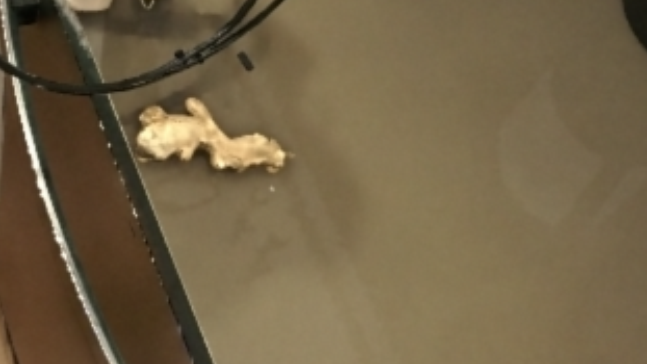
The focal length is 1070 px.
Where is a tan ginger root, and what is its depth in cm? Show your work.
Location: (161, 146)
Edge pixels: (141, 126), (278, 144)
Size in pixels = √((278 - 141)² + (144 - 126)²) = 138 px
Physical size ≈ 9.6 cm
Distance from the camera = focal length × physical size / size in pixels = 1070 × 9.6 / 138 = 74.4 cm
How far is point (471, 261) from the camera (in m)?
0.77
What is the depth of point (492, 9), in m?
0.89
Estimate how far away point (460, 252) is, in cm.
76.6
